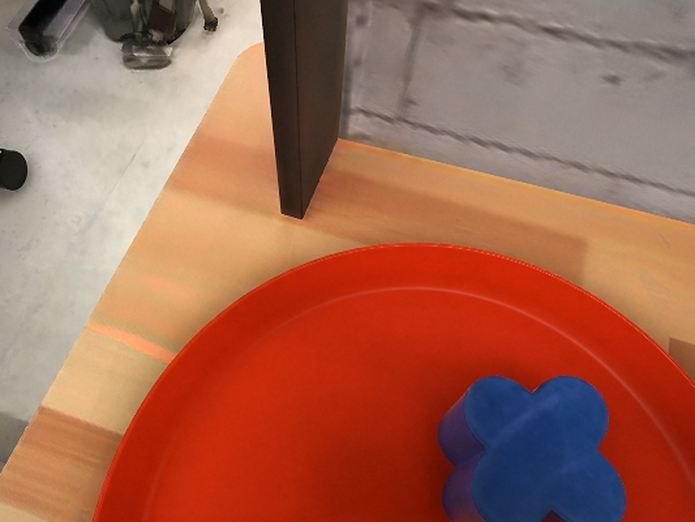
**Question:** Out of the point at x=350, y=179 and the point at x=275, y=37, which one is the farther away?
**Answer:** My answer is the point at x=350, y=179.

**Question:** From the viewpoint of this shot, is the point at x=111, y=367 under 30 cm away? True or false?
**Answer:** True.

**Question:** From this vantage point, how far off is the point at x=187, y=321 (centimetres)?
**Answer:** Approximately 19.2 cm.

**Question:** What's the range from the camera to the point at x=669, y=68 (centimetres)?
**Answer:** I'd say 16.5 cm.

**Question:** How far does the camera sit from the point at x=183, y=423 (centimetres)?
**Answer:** It's roughly 17.0 cm from the lens.

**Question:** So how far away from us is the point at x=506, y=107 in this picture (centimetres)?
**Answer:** Estimated at 19.5 cm.

